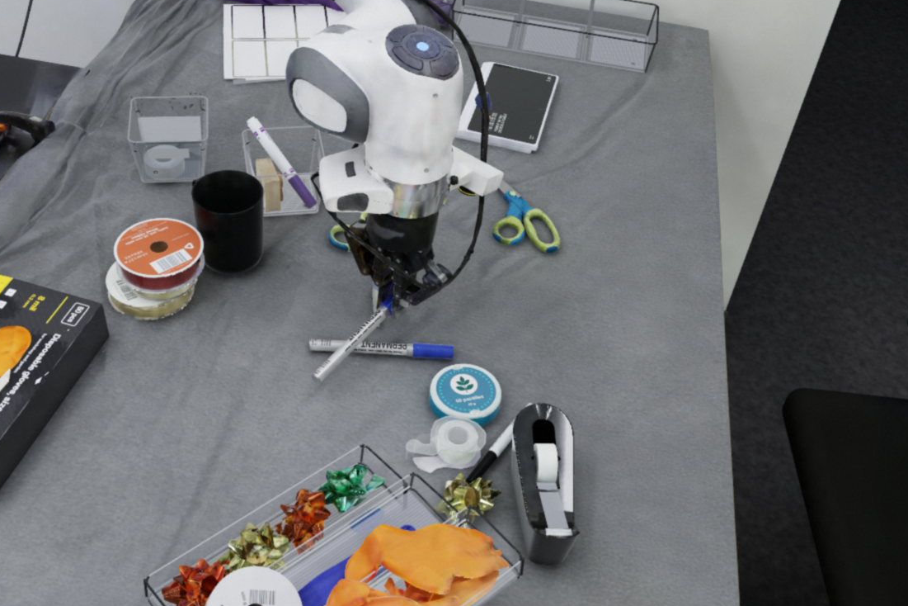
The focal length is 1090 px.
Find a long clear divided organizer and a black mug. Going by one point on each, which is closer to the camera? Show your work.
Long clear divided organizer: at (575, 46), depth ≈ 172.9 cm
Black mug: at (238, 241), depth ≈ 128.2 cm
Comparison: 128.2 < 172.9
Closer: black mug
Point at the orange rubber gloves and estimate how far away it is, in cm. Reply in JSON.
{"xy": [437, 590], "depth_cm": 87.2}
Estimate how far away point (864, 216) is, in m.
2.70
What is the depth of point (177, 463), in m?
1.12
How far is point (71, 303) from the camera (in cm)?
119.2
